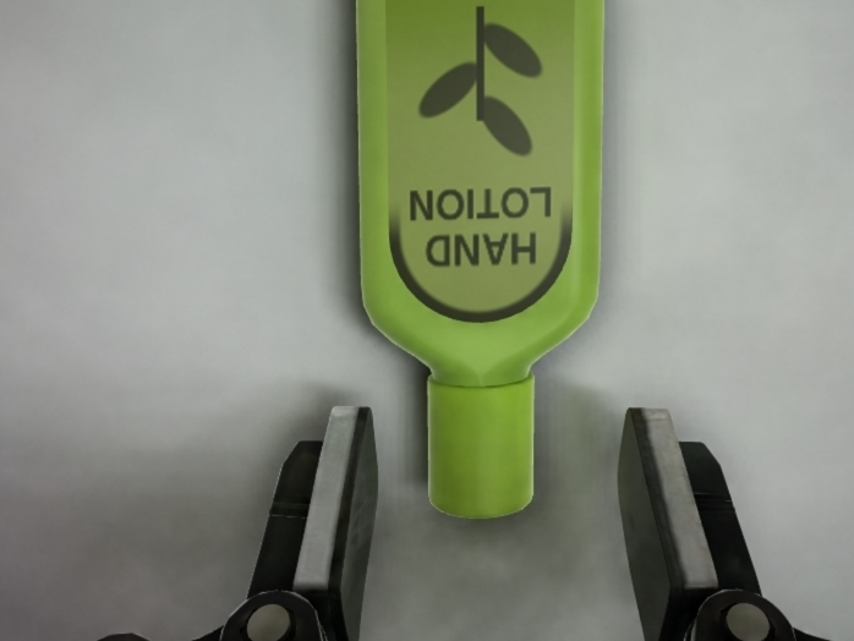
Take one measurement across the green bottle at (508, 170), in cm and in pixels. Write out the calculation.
Actual span ≈ 4.1 cm
Edge pixels: (358, 170), (601, 170)
Apparent span = 601 − 358 = 243 px
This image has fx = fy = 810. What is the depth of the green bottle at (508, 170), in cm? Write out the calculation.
Distance = focal length × actual span / apparent span = 810 × 4.1 / 243 = 13.7 cm
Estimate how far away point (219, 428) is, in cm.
16.0
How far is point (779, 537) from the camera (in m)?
0.165
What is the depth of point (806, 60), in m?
0.152
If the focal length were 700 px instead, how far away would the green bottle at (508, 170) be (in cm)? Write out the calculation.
Distance = focal length × actual span / apparent span = 700 × 4.1 / 243 = 11.8 cm
